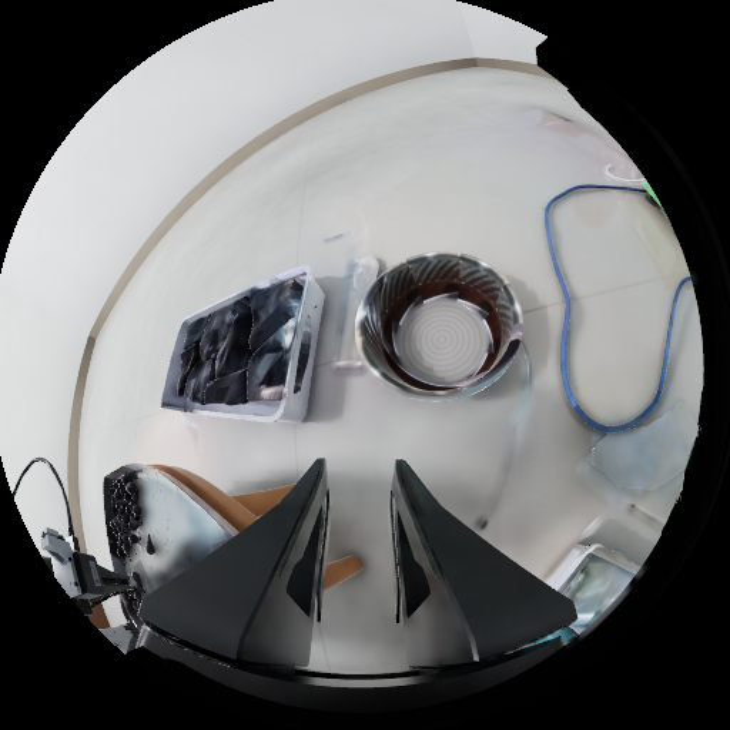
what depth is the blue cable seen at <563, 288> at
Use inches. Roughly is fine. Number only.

10

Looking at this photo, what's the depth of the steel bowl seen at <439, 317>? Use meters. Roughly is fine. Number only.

0.31

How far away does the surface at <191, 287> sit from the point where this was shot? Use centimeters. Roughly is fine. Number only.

63

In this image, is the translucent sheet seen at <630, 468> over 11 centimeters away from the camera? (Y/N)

Y.

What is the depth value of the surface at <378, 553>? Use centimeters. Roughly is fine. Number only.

24

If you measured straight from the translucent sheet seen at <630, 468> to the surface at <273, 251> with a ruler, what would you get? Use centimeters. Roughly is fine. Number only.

70

